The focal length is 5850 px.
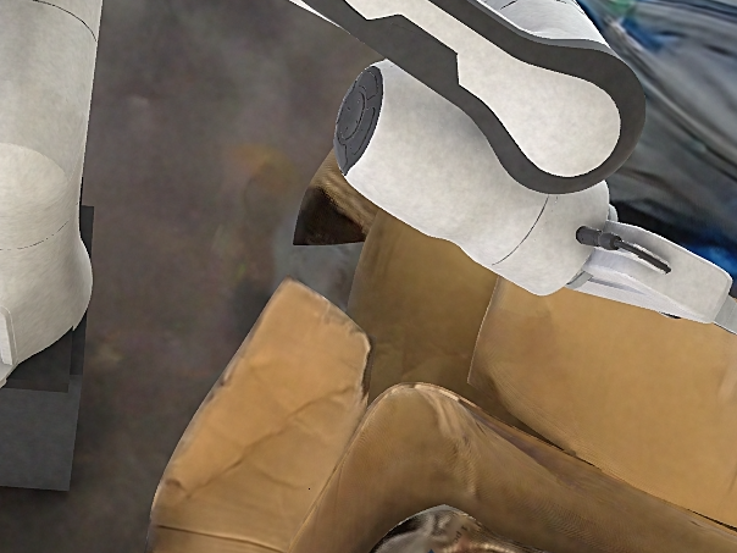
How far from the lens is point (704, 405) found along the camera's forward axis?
406.2 cm

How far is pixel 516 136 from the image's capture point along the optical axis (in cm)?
363.5

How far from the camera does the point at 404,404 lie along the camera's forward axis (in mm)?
4127

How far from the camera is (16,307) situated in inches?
162.76

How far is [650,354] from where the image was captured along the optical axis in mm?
4066

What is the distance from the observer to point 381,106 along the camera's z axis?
12.164 feet

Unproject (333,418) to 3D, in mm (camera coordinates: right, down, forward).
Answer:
(-24, 98, 4067)

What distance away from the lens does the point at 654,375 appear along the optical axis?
407.0cm

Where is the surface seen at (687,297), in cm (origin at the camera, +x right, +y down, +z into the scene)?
(20.4, 1.3, 373.6)

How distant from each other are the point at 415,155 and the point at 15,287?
50.6cm

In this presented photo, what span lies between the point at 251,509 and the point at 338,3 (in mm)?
553

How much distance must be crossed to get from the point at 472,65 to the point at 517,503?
2.252 feet

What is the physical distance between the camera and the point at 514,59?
11.878 feet

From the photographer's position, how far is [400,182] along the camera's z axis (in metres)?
3.72

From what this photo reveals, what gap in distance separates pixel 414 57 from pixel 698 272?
0.26 meters

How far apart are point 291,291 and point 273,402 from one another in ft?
0.28

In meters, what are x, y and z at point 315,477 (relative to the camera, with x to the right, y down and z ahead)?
(-0.037, 0.139, 4.043)

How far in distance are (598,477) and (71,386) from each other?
40.0 centimetres
